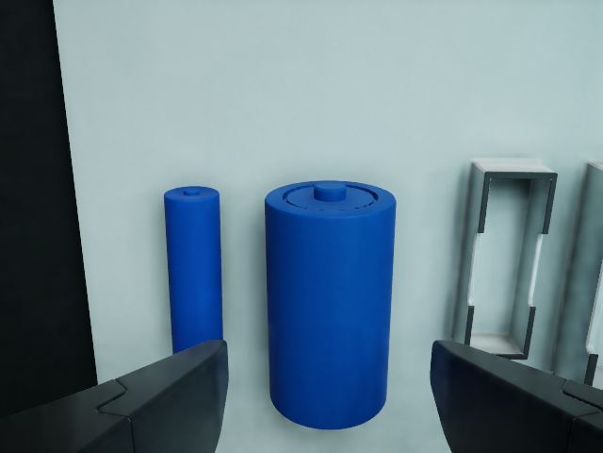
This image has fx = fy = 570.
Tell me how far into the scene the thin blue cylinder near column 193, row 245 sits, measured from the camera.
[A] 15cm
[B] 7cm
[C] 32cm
[A]
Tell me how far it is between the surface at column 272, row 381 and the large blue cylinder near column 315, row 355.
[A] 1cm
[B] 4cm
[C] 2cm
[C]
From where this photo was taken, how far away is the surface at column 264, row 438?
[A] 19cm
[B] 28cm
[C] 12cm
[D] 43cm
[A]
